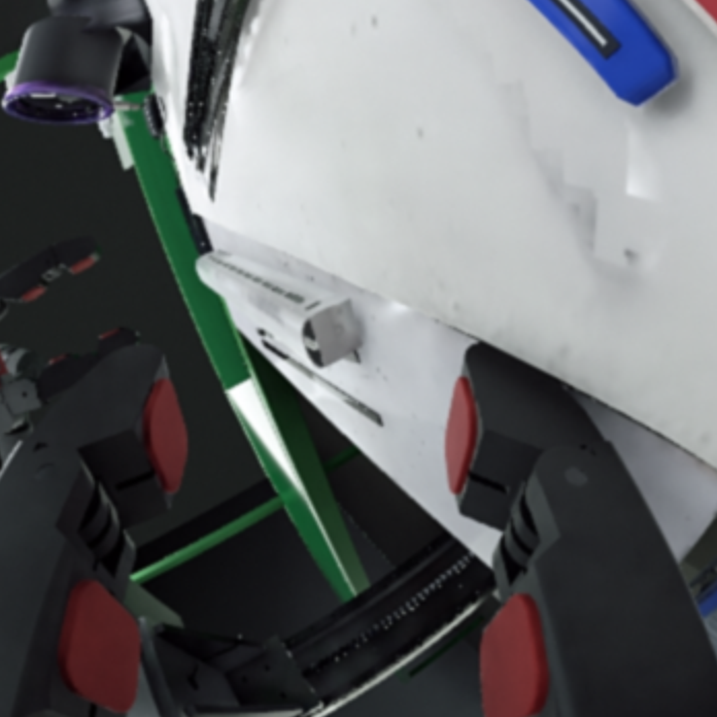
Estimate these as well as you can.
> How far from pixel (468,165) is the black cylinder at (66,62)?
Best guess: 370 millimeters.
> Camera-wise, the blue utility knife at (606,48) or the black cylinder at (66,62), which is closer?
Going with the blue utility knife.
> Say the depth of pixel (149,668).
Depth: 321 millimeters.
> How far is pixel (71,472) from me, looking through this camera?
Approximately 80 millimeters.
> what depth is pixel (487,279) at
Around 116 millimeters.
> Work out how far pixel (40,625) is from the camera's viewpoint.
Pixel (40,625) sits about 48 millimeters away.
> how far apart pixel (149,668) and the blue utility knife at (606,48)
552 millimeters
